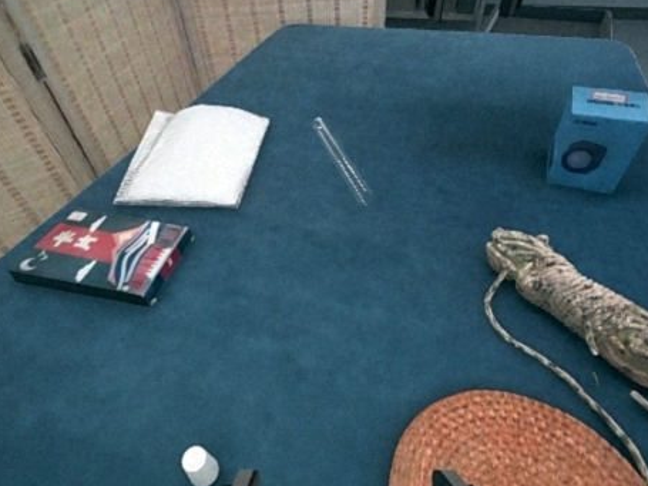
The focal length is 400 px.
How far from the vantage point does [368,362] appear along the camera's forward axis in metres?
0.318

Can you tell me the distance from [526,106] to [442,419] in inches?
20.86

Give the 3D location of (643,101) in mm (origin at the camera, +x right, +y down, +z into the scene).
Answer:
(332, -146, 432)

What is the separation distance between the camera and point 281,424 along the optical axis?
0.930 feet

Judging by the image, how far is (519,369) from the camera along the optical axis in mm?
310

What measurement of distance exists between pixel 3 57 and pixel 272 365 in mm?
565

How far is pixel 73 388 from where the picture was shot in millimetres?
307

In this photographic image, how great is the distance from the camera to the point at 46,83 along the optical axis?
0.574m

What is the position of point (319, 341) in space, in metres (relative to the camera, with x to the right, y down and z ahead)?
(-0.004, 0.085, 0.333)

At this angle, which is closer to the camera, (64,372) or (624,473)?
(624,473)

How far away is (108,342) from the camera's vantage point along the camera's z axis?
33.7 cm

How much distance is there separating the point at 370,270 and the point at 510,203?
0.628 ft

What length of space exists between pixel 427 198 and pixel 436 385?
23.3cm

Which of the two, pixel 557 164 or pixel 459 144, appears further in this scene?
pixel 459 144

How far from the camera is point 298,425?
0.282 meters

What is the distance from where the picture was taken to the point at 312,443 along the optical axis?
273 millimetres

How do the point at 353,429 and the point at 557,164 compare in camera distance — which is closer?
the point at 353,429

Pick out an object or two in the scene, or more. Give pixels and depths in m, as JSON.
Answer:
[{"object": "small white tapered cylinder", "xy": [208, 471], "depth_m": 0.247}, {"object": "blue box", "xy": [591, 128], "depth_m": 0.426}, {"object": "glass tube", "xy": [325, 137], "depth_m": 0.543}]
